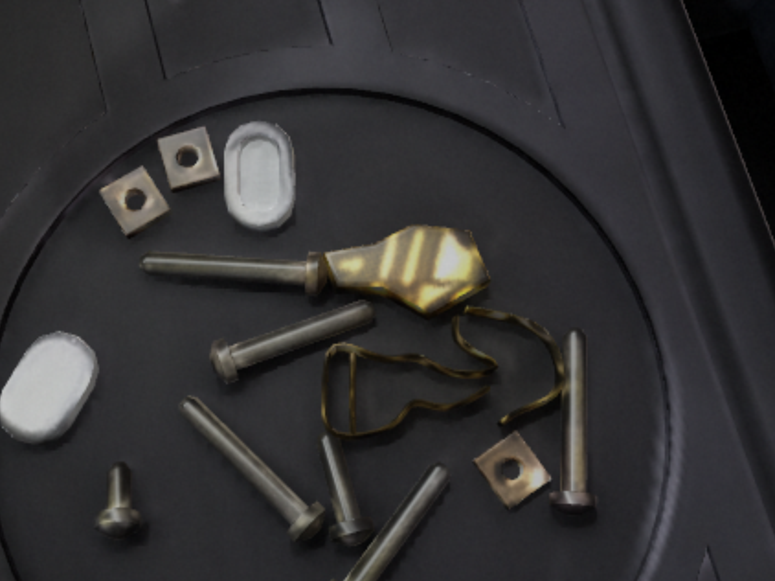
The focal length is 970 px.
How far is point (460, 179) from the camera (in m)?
0.134
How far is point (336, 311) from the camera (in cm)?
12.7
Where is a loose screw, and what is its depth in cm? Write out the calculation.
Location: (575, 429)
Edge pixels: (572, 327), (572, 516)
Size in pixels = 516 - 327 = 189 px
Real size ≈ 2.4 cm
Depth = focal length · real size / size in pixels = 970 · 2.4 / 189 = 12.3 cm
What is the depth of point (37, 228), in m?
0.130
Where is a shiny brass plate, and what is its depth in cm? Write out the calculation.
Location: (428, 278)
Edge pixels: (352, 294), (479, 253)
Size in pixels = √((479 - 352)² + (294 - 253)²) = 133 px
Real size ≈ 1.7 cm
Depth = focal length · real size / size in pixels = 970 · 1.7 / 133 = 12.4 cm
